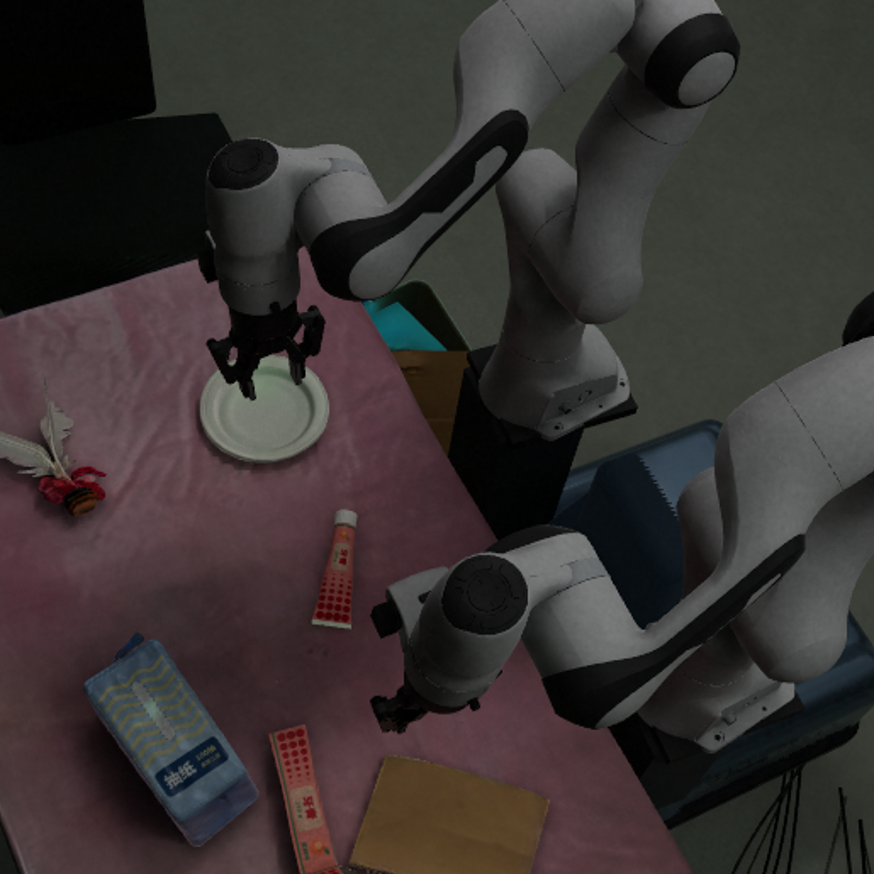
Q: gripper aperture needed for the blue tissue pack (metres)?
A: The blue tissue pack has a width of 0.10 m.
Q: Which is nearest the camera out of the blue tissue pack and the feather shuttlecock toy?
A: Looking at the blue tissue pack and the feather shuttlecock toy, what sits nearer the lens is the blue tissue pack.
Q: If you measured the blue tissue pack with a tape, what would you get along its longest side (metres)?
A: Measured end to end, the blue tissue pack is approximately 0.24 m.
